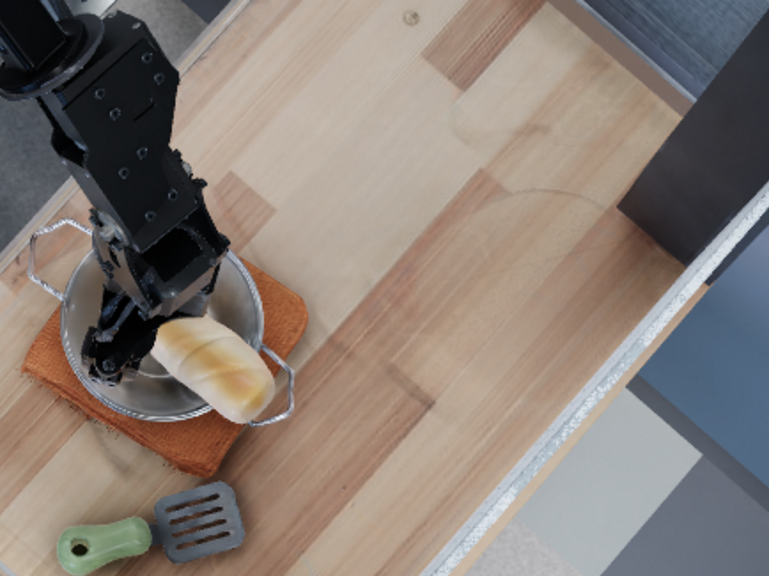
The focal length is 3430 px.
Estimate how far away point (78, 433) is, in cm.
162.4
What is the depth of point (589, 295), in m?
1.67
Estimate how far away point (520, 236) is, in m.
1.67
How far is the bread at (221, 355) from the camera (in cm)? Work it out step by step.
Actual span ≈ 3.3 cm
Opposite edges: (193, 391), (238, 335)
Span in the image = √((238 - 193)² + (391 - 335)²) = 72 px
Depth = focal length × actual span / span in the image = 3430 × 3.3 / 72 = 157.2 cm
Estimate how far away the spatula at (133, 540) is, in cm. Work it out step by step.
Actual span ≈ 8.8 cm
Opposite edges: (60, 562), (238, 511)
Span in the image = √((238 - 60)² + (562 - 511)²) = 185 px
Depth = focal length × actual span / span in the image = 3430 × 8.8 / 185 = 163.2 cm
